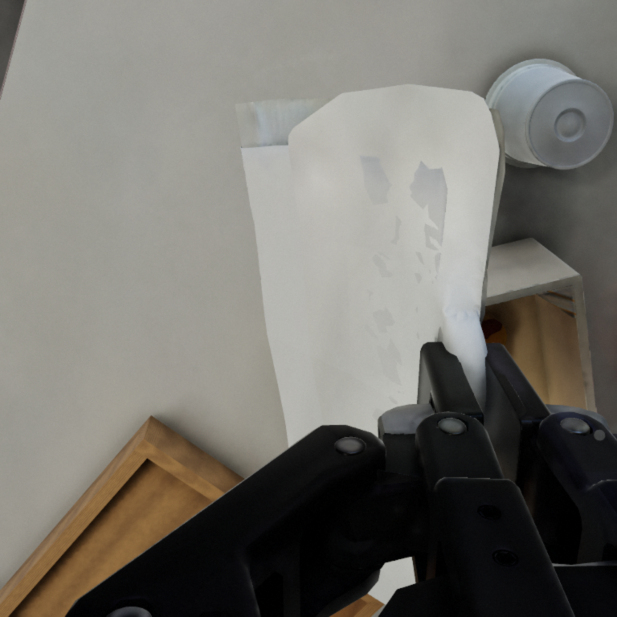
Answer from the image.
The estimated depth of the white coffee capsule near (527, 100) from the camera is 308 mm.
The distance of the white coffee capsule near (527, 100) from the wooden tray near (182, 462) is about 242 mm.
Of the wooden tray near (182, 462) and the spot at pixel (390, 251), the one nearer the lens is the spot at pixel (390, 251).
